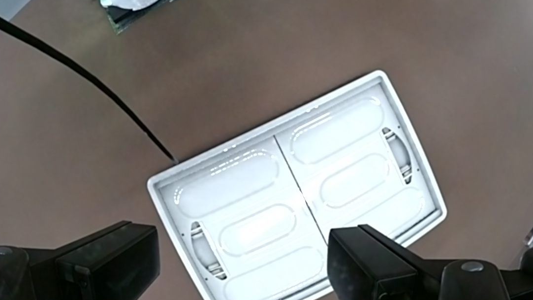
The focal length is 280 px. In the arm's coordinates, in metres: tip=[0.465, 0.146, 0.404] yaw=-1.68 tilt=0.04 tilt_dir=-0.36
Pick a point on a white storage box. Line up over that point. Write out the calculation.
White storage box: at (232, 191)
Going straight down, the gripper lands at: (253, 185)
Offset right in the image ≈ -0.033 m
Offset up in the image ≈ -0.009 m
Image right, in the arm's axes = (cos(yaw), sin(yaw)) = (cos(-1.68), sin(-1.68)) = (-0.109, -0.994)
Image up, in the arm's axes = (-sin(yaw), cos(yaw)) = (0.994, -0.109)
Move = offset right × image right + offset up × image up = -0.033 × (-0.109, -0.994) + (-0.009) × (0.994, -0.109) = (-0.005, 0.034) m
Goal = tip + move = (0.465, 0.146) + (-0.005, 0.034) = (0.460, 0.180) m
Length of the move = √((-0.005)² + 0.034²) = 0.034 m
Lined up before the move (within 0.02 m)? 0.034 ≥ 0.02, so no
